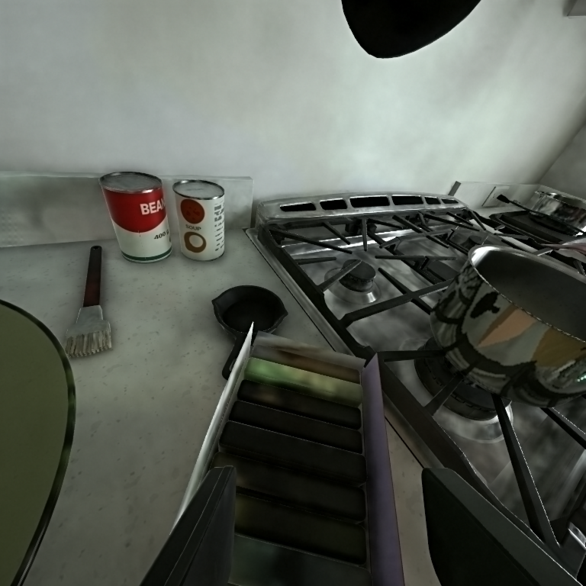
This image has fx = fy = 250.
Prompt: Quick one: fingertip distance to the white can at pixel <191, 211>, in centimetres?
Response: 38.6cm

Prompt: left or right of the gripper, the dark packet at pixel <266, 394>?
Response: left

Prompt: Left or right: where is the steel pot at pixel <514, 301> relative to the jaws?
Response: right

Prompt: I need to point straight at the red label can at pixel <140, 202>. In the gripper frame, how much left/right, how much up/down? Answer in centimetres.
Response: left 21.7cm, up 20.8cm

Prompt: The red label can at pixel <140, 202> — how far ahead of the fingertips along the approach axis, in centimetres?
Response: 25.0cm

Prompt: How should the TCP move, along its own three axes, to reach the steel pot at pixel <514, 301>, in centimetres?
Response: right 29.9cm, up 7.7cm, forward 27.6cm

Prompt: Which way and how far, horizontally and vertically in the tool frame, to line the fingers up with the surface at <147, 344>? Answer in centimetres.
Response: left 17.9cm, up 2.1cm

